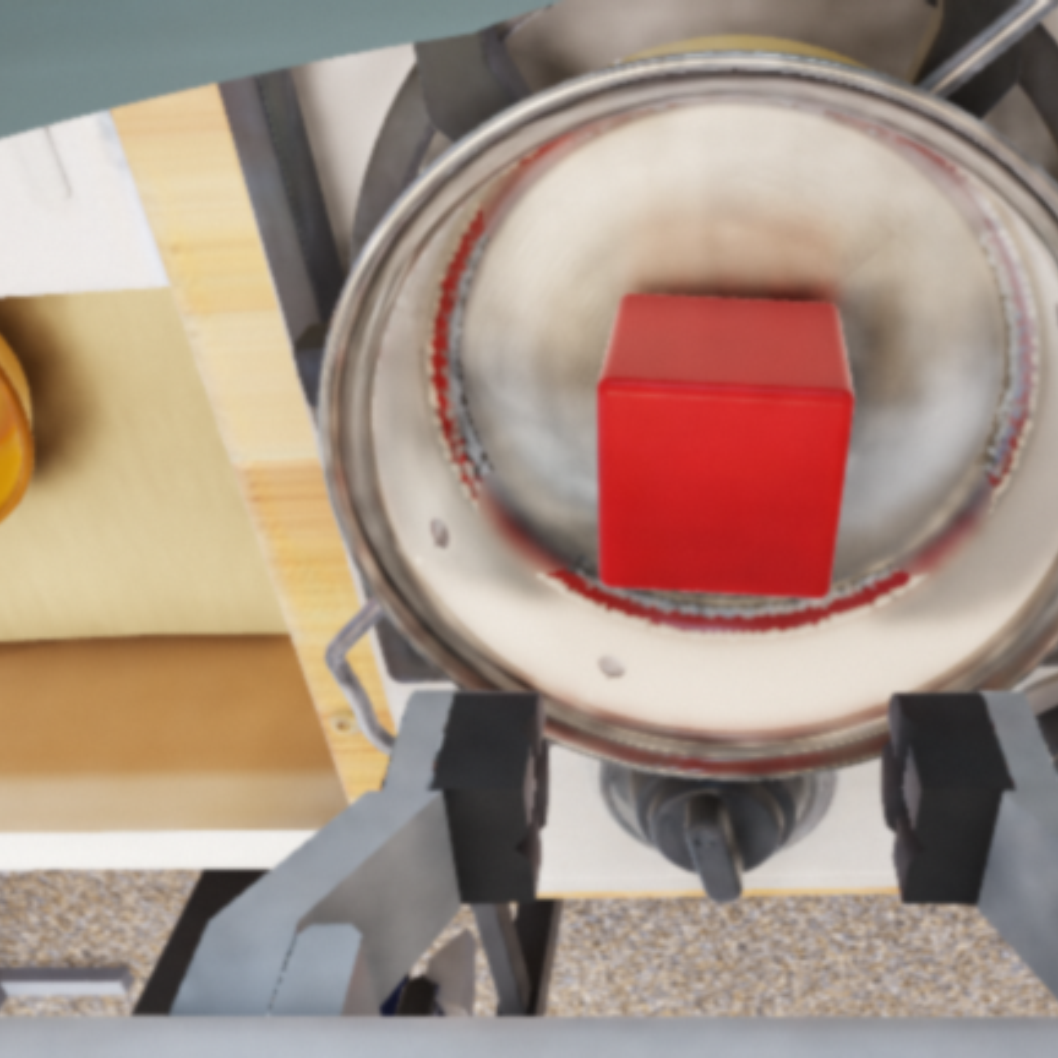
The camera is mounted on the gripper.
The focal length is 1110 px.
what depth is the red cube at
13.3 cm

Please work out how wide the red cube is.
2.9 cm

